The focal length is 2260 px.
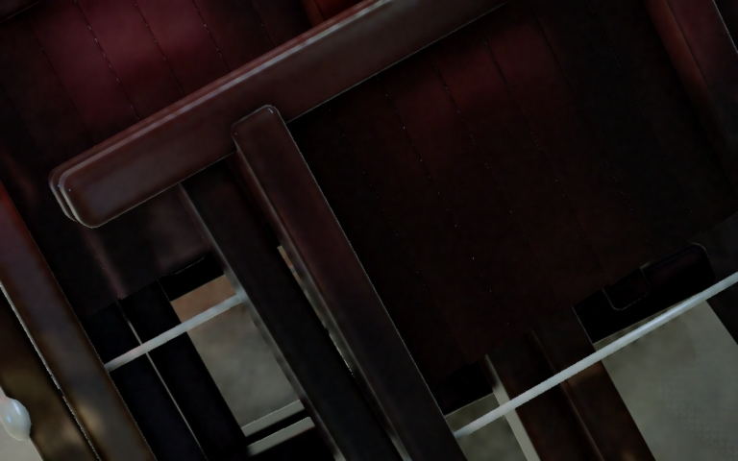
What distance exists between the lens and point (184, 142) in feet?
2.94

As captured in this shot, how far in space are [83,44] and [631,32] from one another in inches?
9.25

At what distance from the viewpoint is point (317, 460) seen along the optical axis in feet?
3.49

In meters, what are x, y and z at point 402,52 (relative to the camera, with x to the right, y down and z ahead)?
(0.013, -0.072, 0.915)

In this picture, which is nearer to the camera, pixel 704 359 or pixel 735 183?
pixel 735 183

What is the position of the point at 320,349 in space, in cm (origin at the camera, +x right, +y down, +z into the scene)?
(-2.0, 4.9, 93.3)

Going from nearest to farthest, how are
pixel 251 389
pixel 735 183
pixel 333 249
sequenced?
pixel 333 249
pixel 735 183
pixel 251 389

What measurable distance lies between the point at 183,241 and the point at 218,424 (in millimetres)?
122

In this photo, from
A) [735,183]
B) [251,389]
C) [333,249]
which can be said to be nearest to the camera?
[333,249]

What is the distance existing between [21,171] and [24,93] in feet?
0.11

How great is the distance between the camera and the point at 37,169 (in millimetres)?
973

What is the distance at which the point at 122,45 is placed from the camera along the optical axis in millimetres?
974

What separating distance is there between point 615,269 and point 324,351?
5.32 inches

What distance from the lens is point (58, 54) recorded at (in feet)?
3.18

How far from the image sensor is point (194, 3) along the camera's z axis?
97.8 centimetres

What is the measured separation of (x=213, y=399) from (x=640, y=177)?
9.43 inches

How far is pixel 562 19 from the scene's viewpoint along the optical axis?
37.37 inches

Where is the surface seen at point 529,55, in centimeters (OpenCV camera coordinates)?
(6.8, -7.4, 94.8)

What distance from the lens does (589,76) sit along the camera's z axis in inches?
37.66

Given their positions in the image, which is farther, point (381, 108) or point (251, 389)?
point (251, 389)

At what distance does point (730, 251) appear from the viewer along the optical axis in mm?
1172

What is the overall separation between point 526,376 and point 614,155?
11.6 cm

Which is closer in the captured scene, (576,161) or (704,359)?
(576,161)
